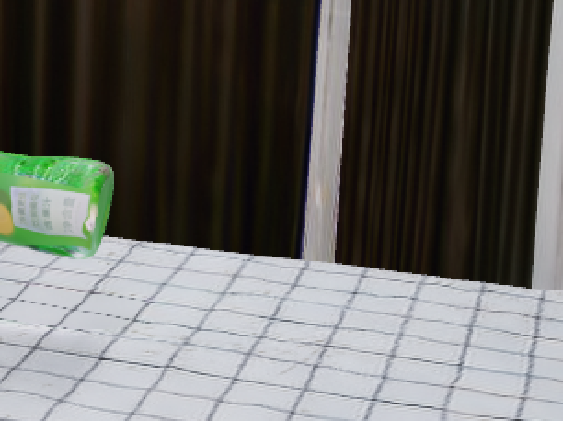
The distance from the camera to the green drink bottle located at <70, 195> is 41 inches.
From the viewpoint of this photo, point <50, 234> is 41 inches away.
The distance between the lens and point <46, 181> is 41 inches.
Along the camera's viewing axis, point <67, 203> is 41 inches out.
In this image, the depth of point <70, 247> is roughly 41 inches.
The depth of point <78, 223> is 41 inches.
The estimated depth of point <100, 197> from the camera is 42 inches.
